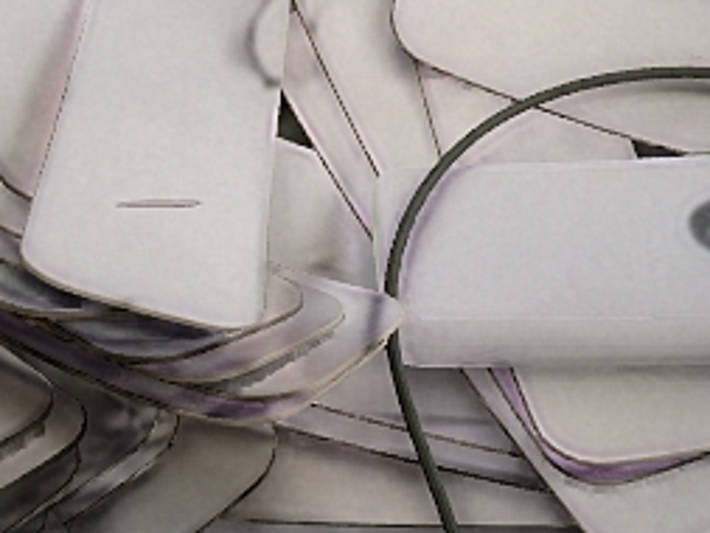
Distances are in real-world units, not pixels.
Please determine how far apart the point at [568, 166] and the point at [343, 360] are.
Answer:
Around 14.2cm.
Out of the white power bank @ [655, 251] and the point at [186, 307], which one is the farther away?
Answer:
The white power bank @ [655, 251] is more distant.
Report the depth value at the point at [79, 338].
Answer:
It's about 47.7cm away.
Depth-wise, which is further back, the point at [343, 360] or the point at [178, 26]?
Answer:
The point at [178, 26] is the more distant one.
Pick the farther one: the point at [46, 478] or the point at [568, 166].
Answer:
My answer is the point at [568, 166].
